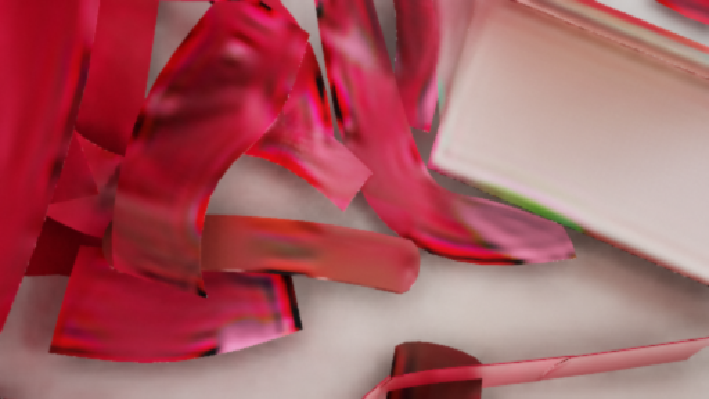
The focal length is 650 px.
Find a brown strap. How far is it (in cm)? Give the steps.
Position in the image: (279, 241)
Edges: (307, 278), (314, 221)
Size in pixels = √((314 − 307)² + (278 − 221)²) = 57 px
Actual size ≈ 1.2 cm
Depth = focal length × actual size / size in pixels = 650 × 1.2 / 57 = 13.7 cm
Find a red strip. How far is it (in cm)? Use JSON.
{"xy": [531, 371], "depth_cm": 13.8}
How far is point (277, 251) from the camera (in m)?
0.136
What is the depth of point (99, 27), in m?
0.148
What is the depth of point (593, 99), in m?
0.163
